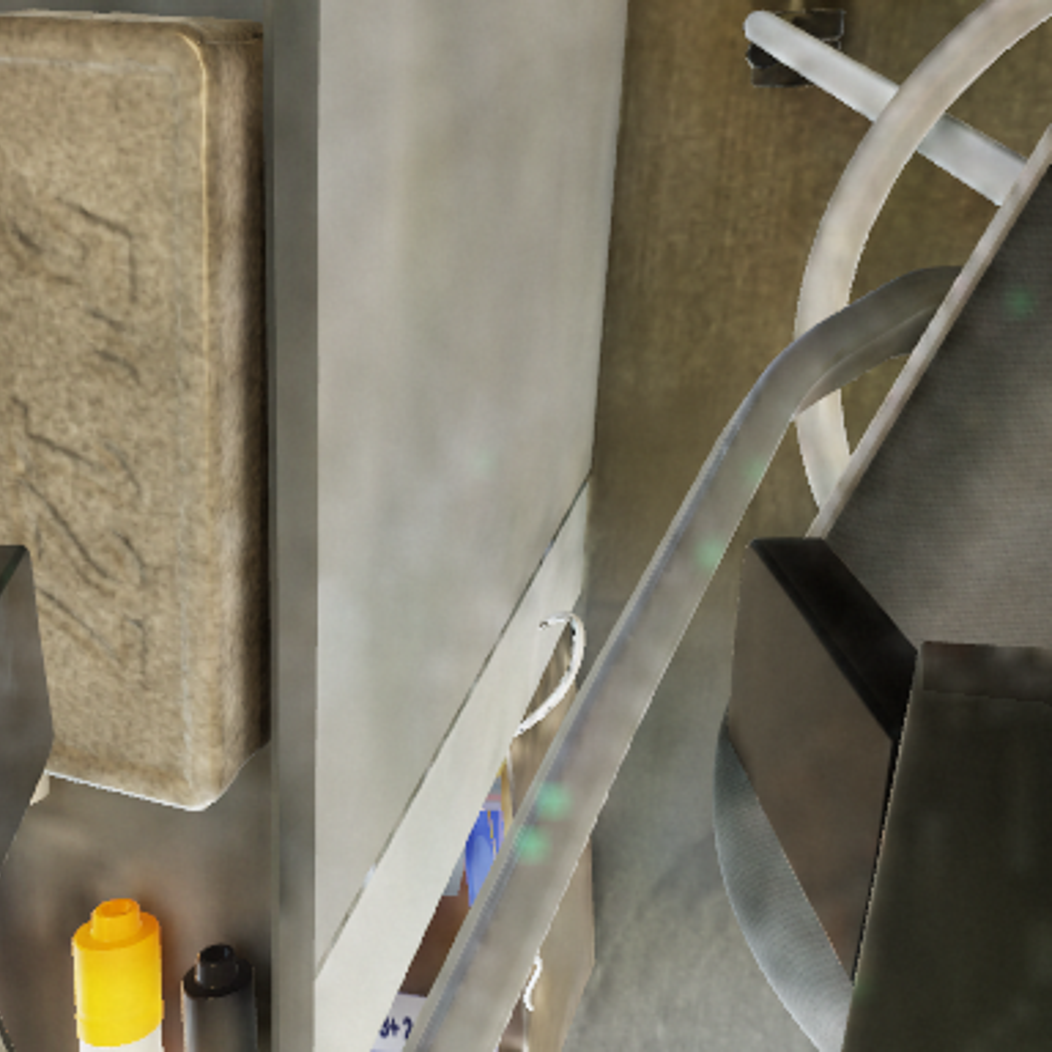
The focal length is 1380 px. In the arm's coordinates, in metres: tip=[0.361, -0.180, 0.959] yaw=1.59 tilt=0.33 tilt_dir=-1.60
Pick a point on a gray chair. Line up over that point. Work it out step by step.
Gray chair: pixel (962, 508)
Where the gripper would land: (788, 80)
Error right in the picture: about 0.076 m
Error up in the picture: about -0.060 m
Picture right, in the arm's axes = (cos(yaw), sin(yaw)) = (cos(1.59), sin(1.59)) = (-0.019, 1.000)
Picture up, in the arm's axes = (-sin(yaw), cos(yaw)) = (-1.000, -0.019)
Move = error right * picture right + error up * picture up = 0.076 * (-0.019, 1.000) + (-0.060) * (-1.000, -0.019) = (0.059, 0.077) m
New position = tip + move = (0.361, -0.180) + (0.059, 0.077) = (0.420, -0.103) m
Length of the move = sqrt(0.059^2 + 0.077^2) = 0.097 m
Lined up before moving (within 0.02 m)? 0.097 >= 0.02, so no
